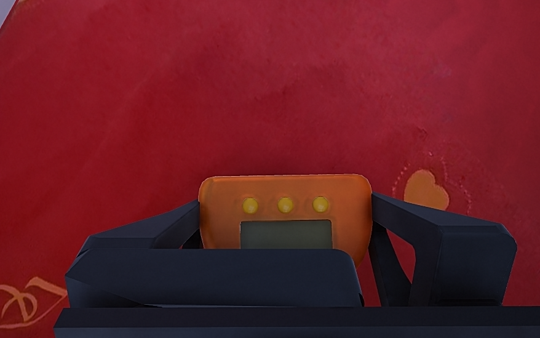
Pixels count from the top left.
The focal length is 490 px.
For this image, is the camera closer to the surface at 30,154 or not, when compared with the surface at 350,215? Reply YES or NO.
=> NO.
Who is nearer to the camera, the surface at 412,108 or the surface at 347,276?
=> The surface at 347,276.
Compute the depth of the surface at 216,3 in camera coordinates. No need to be exact.
=> 0.31 meters.
I need the actual distance from the surface at 31,330 to the surface at 216,3, not the on-screen one. No need to be exact.
=> 0.22 meters.
So how far away from us is the surface at 31,330 in this picture? No need to be exact.
=> 0.27 meters.
At what distance from the camera does the surface at 397,39 appear? No need to be exact.
=> 0.30 meters.
